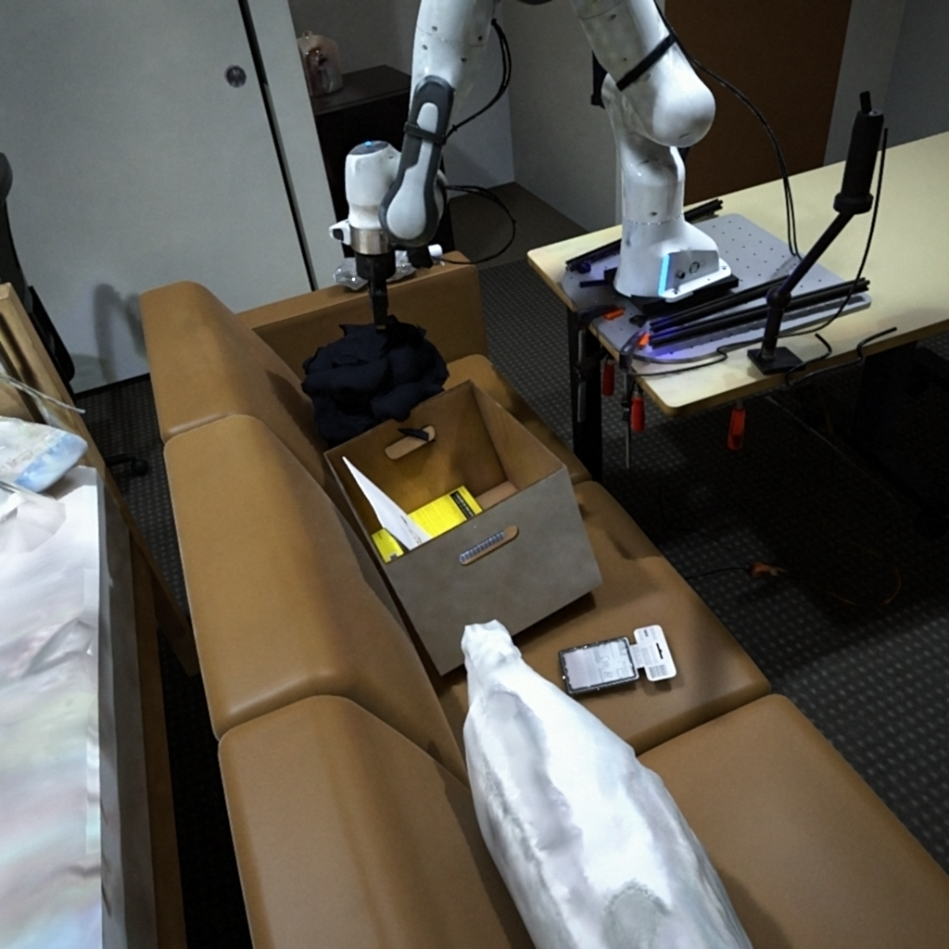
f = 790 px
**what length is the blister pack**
0.17 m

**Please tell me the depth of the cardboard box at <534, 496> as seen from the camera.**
1.20 m

